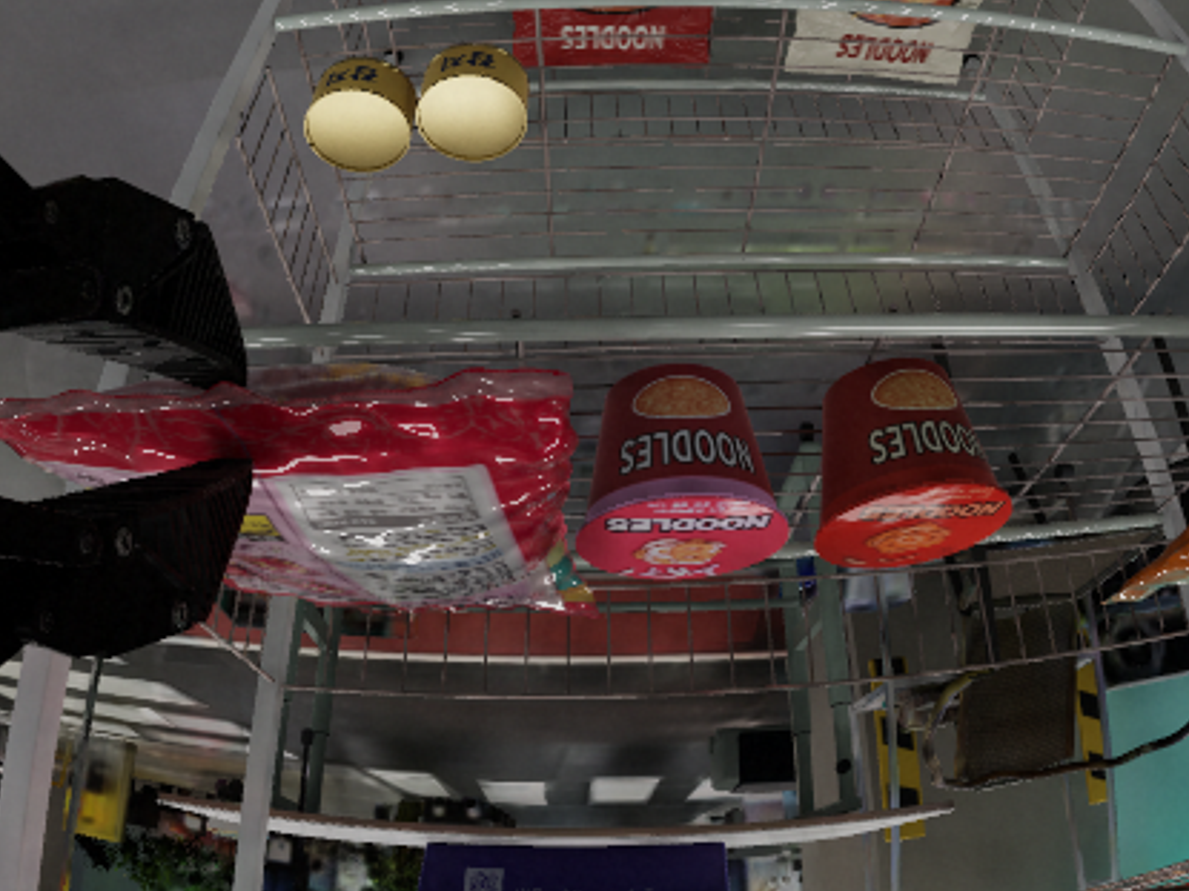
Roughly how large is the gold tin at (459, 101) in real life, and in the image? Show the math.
Real size ≈ 7.2 cm
Opposite edges: (419, 101), (527, 101)
Size in the image = 527 − 419 = 108 px
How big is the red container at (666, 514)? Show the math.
Real size ≈ 7.3 cm
Opposite edges: (593, 471), (764, 471)
Size in the image = 764 − 593 = 171 px
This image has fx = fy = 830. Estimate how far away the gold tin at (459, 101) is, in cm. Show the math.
Depth = focal length × real size ÷ size in the image = 830 × 7.2 ÷ 108 = 55.3 cm
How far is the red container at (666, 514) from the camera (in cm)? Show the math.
Depth = focal length × real size ÷ size in the image = 830 × 7.3 ÷ 171 = 35.4 cm
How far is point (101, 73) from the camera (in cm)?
88.7
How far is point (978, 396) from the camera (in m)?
1.452
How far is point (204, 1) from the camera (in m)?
0.816
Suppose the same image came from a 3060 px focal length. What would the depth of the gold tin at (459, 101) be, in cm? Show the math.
Depth = focal length × real size ÷ size in the image = 3060 × 7.2 ÷ 108 = 204.0 cm
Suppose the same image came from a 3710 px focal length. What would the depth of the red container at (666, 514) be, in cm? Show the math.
Depth = focal length × real size ÷ size in the image = 3710 × 7.3 ÷ 171 = 158.4 cm
